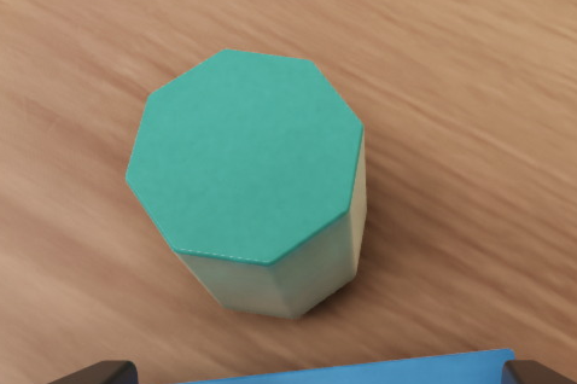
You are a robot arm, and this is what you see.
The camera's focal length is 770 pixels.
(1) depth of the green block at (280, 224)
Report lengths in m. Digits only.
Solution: 0.114
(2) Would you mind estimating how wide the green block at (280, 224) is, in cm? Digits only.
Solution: 3.5
